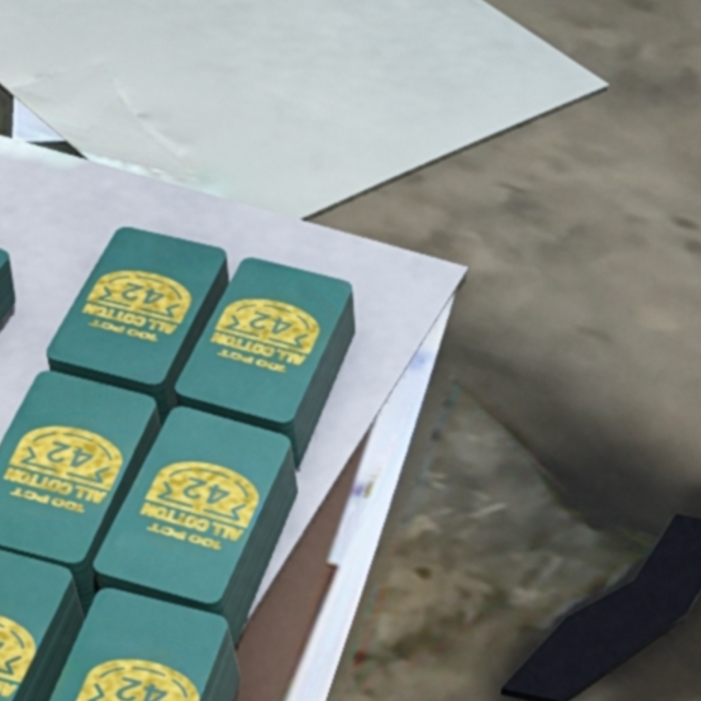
(1) Of the two, the pale paper near x=35, y=127 and the navy scrap near x=692, y=563, which one is farther back?
Solution: The pale paper, it's more distant.
(2) Please report the distance between the lens and the spot at pixel x=97, y=381. In millimeters, please.
Solution: Approximately 828 mm.
(3) Say the depth of the spot at pixel x=554, y=376. In millimeters, please.
Solution: The depth is 887 mm.
(4) Find the depth of the spot at pixel x=614, y=387. In millimeters, please.
Solution: Roughly 885 mm from the viewpoint.
(5) In this picture, how far from the camera is the spot at pixel x=554, y=220? In millimeters, please.
Solution: The depth is 956 mm.
